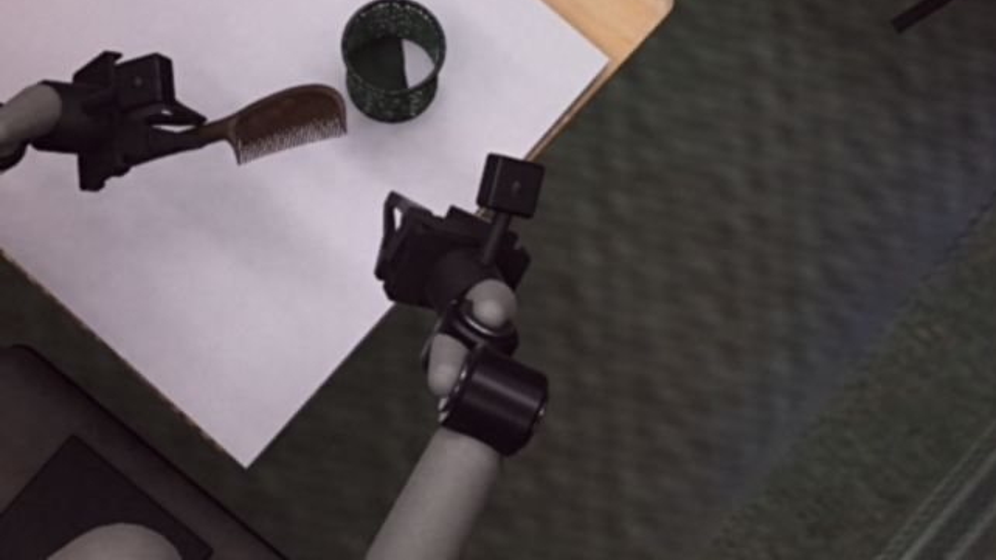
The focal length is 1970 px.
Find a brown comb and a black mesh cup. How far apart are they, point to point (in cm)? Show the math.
Brown comb: pixel (262, 118), depth ≈ 163.8 cm
Black mesh cup: pixel (377, 69), depth ≈ 179.6 cm
Difference across the image ≈ 9.5 cm
Depth difference = 179.6 - 163.8 = 15.8 cm
Straight-line distance = √(difference across the image² + depth difference²) = √(9.5² + 15.8²) = 18.4 cm
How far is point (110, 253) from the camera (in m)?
1.73
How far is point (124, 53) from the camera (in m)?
1.78
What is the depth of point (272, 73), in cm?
178.6
